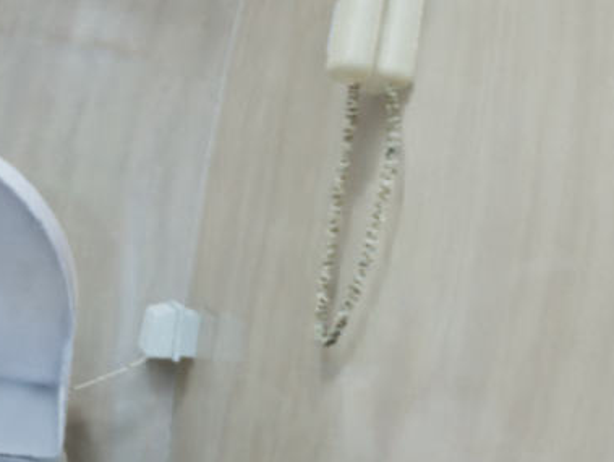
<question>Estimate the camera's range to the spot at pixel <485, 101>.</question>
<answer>45.6cm.</answer>
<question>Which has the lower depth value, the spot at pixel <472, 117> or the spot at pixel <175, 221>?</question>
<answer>The spot at pixel <472, 117>.</answer>
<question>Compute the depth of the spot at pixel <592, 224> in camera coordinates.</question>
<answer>33.8cm.</answer>
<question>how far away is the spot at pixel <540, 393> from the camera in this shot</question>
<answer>34.9cm.</answer>
